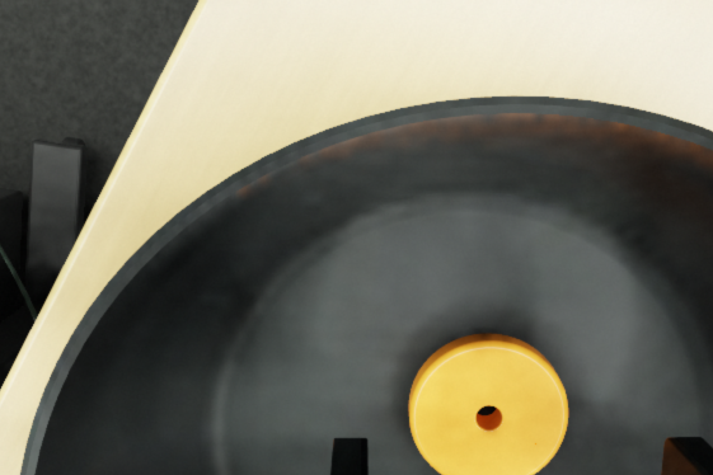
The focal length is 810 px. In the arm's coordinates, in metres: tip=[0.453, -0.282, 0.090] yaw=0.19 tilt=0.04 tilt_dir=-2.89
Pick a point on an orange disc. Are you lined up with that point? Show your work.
Orange disc: pixel (496, 461)
Going straight down, the gripper lands at: (488, 407)
Offset right in the image ≈ 0.001 m
Offset up in the image ≈ -0.009 m
Image right, in the arm's axes = (cos(yaw), sin(yaw)) = (cos(0.19), sin(0.19)) = (0.982, 0.189)
Image up, in the arm's axes = (-sin(yaw), cos(yaw)) = (-0.189, 0.982)
Move = offset right × image right + offset up × image up = 0.001 × (0.982, 0.189) + (-0.009) × (-0.189, 0.982) = (0.003, -0.009) m
New position = tip + move = (0.453, -0.282) + (0.003, -0.009) = (0.456, -0.291) m
Length of the move = √(0.003² + (-0.009)²) = 0.009 m
Lined up (within 0.02 m)? 0.009 < 0.02, so yes
